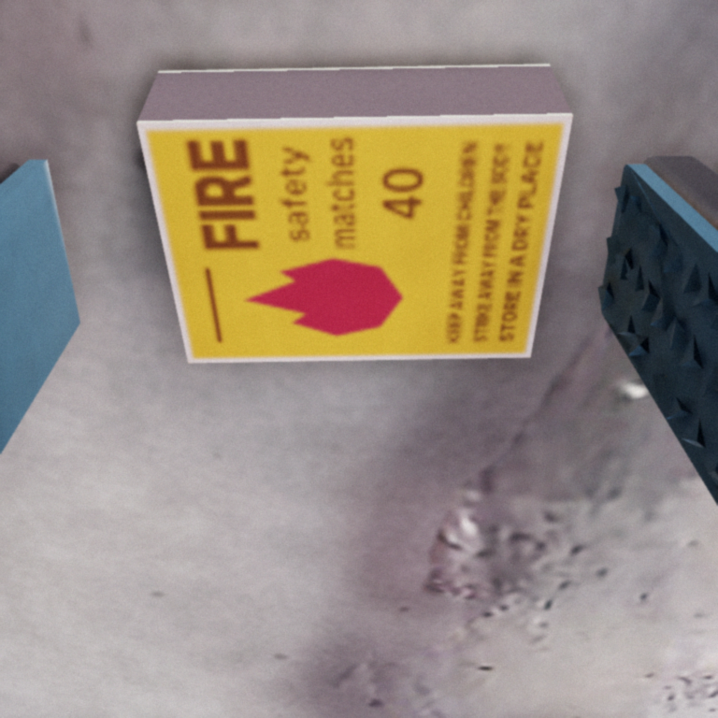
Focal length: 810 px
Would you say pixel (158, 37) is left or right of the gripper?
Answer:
Left for pixel (158, 37).
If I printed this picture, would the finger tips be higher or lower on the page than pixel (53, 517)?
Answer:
The finger tips are higher in the picture.
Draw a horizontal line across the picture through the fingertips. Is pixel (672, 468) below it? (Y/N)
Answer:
Y.
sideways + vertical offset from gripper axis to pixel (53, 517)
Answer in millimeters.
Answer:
It's 58 mm left and 75 mm down.
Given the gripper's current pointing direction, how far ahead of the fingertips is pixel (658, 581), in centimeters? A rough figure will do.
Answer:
It's 4 cm.
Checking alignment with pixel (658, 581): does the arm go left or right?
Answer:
Right!
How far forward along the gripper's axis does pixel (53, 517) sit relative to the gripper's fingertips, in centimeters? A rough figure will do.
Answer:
Roughly 4 cm.
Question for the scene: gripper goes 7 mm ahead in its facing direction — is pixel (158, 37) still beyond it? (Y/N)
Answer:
Y.
